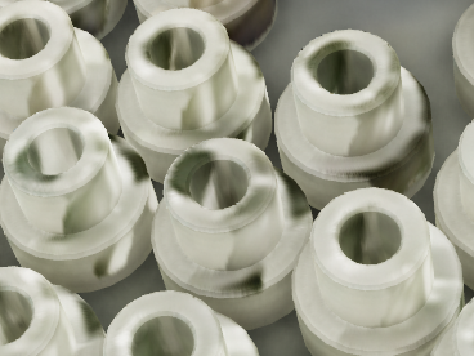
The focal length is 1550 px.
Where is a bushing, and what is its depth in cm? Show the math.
Pixel: (390, 317)
Endpoints: (302, 249), (446, 328)
Size in the image = sqrt((446 - 302)**2 + (328 - 249)**2) = 164 px
Physical size ~ 2.9 cm
Depth = focal length * physical size / size in the image = 1550 * 2.9 / 164 = 27.4 cm
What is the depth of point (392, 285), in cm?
25.0
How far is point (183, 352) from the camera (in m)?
0.263
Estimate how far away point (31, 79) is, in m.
0.293
